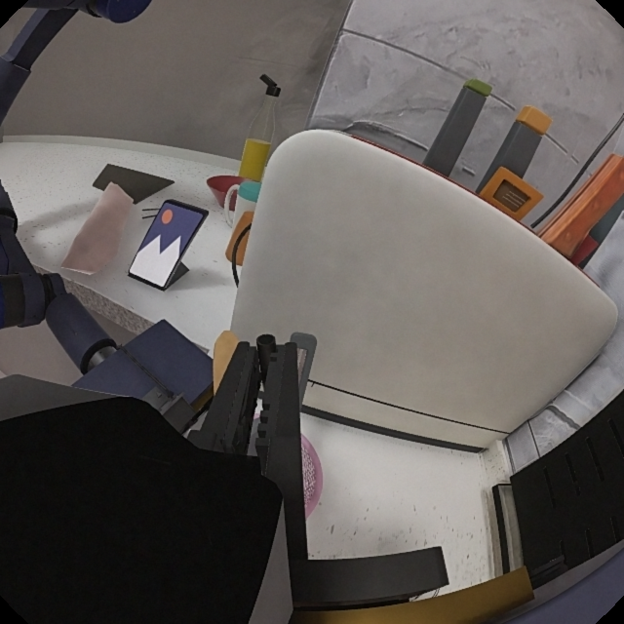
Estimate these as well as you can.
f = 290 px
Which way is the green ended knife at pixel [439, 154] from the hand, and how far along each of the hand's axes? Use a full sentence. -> Expressed in the hand's own frame, the displacement to the green ended knife at pixel [439, 154] is 10.8 centimetres right, 7.2 centimetres up and 14.4 centimetres forward.
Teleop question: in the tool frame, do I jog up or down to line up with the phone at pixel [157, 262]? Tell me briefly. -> You'd move down.
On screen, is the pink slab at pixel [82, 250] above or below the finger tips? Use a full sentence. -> The pink slab at pixel [82, 250] appears above the finger tips in the 2D image.
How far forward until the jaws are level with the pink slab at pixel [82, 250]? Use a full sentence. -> The approach-axis offset between the TCP and the pink slab at pixel [82, 250] is 25.9 centimetres.
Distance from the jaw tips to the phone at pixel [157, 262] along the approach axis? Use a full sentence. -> Ignoring sideways offset, the phone at pixel [157, 262] is ahead of the fingertips along the tool axis by 27.8 centimetres.
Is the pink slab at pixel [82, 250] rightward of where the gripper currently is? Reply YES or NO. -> NO
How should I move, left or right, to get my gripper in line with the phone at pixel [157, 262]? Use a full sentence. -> To line up with the phone at pixel [157, 262], the gripper must shift left.
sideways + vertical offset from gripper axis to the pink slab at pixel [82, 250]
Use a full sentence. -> It's 32.5 centimetres left and 2.4 centimetres down in the gripper's frame.
